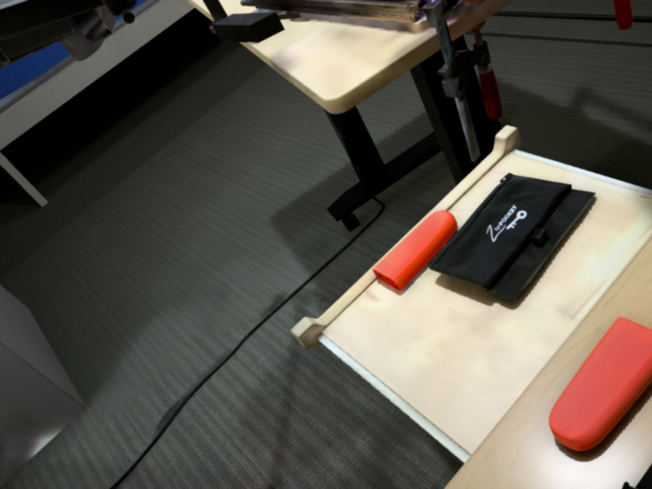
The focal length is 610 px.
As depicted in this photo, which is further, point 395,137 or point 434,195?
point 395,137

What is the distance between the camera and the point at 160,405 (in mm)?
1755

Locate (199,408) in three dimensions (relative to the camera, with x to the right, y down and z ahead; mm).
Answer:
(-346, 451, 1678)

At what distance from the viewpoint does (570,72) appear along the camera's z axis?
79.33 inches

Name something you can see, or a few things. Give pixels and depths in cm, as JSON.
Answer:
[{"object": "red case", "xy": [596, 389], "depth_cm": 40.9}, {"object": "black pouch", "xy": [524, 238], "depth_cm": 63.2}]

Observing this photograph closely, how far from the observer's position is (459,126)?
0.947 metres

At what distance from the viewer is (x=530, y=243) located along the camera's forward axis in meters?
0.635

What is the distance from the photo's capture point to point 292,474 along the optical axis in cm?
140.1

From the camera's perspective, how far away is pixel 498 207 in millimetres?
672

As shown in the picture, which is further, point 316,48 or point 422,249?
point 316,48

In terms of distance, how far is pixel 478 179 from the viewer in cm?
74.9

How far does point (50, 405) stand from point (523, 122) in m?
1.696

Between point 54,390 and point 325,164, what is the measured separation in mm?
1177

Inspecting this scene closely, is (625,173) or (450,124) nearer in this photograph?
(450,124)

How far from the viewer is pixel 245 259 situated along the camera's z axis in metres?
2.075

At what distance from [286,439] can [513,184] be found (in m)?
1.006

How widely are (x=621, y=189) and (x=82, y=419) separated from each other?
67.60 inches

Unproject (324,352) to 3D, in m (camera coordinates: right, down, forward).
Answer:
(-0.004, 0.289, 1.620)
